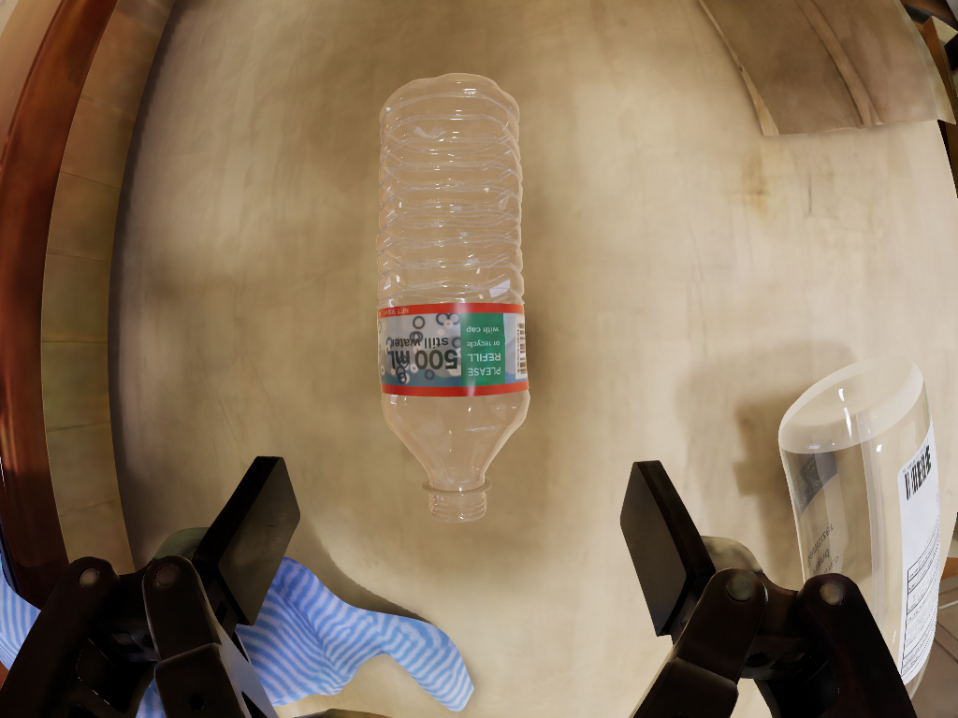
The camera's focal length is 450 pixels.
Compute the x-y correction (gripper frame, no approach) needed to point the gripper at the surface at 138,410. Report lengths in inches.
Left 10.6 inches and down 3.2 inches.
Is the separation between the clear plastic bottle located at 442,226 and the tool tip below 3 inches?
No.
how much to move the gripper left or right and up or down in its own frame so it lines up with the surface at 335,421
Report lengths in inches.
Left 3.0 inches and down 2.2 inches.
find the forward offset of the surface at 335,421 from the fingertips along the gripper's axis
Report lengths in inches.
Around 4.4 inches.
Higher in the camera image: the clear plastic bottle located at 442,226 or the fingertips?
The clear plastic bottle located at 442,226.
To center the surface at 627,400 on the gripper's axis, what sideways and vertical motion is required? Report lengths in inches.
Right 3.0 inches and down 1.1 inches.
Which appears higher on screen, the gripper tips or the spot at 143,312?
The spot at 143,312.
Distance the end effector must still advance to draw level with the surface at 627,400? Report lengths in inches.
Around 3.3 inches.
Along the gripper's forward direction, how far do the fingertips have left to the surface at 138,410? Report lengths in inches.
Around 5.9 inches.
